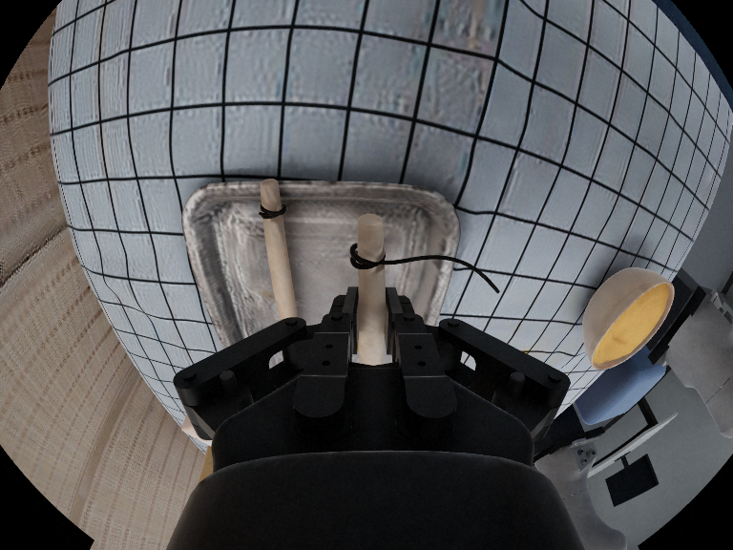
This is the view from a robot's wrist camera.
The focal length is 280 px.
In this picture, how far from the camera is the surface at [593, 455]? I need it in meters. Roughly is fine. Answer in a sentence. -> The estimated depth of the surface at [593, 455] from the camera is 0.47 meters.
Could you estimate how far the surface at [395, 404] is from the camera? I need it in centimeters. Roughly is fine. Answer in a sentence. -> The surface at [395, 404] appears at a camera distance of 7 centimeters.
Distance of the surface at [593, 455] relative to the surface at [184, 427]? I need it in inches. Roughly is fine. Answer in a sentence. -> The distance of the surface at [184, 427] from the surface at [593, 455] is about 36 inches.
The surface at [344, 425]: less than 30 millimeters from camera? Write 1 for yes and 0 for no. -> 0
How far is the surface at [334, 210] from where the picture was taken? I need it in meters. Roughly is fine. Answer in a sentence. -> The z-distance from the camera to the surface at [334, 210] is 0.18 meters.
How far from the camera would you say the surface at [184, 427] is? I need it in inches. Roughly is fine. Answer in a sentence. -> Looking through the camera, the surface at [184, 427] is about 10 inches away.
